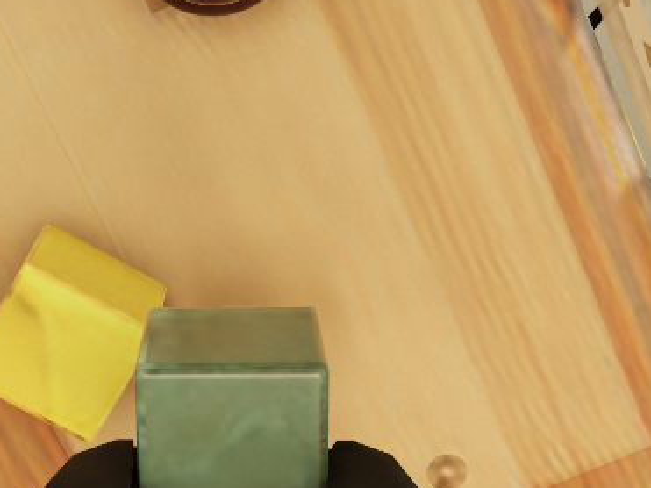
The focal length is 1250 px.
How much extra depth does the surface at (x=620, y=337) have over the yellow block at (x=58, y=358)?
Options: 97 millimetres | 38 millimetres | 156 millimetres | 60 millimetres
38 millimetres
Between the surface at (x=121, y=471) and the surface at (x=543, y=476), what's closest to the camera?
Options: the surface at (x=121, y=471) | the surface at (x=543, y=476)
the surface at (x=121, y=471)
What is the depth value of the surface at (x=465, y=64)?
Options: 261 millimetres | 466 millimetres
261 millimetres
Give an estimate of the distance between the surface at (x=465, y=64) and the yellow block at (x=58, y=358).
Options: 28 millimetres | 53 millimetres | 15 millimetres | 102 millimetres
102 millimetres
Find the distance between the surface at (x=86, y=385) and the camera.
Options: 59 millimetres | 120 millimetres | 244 millimetres
244 millimetres
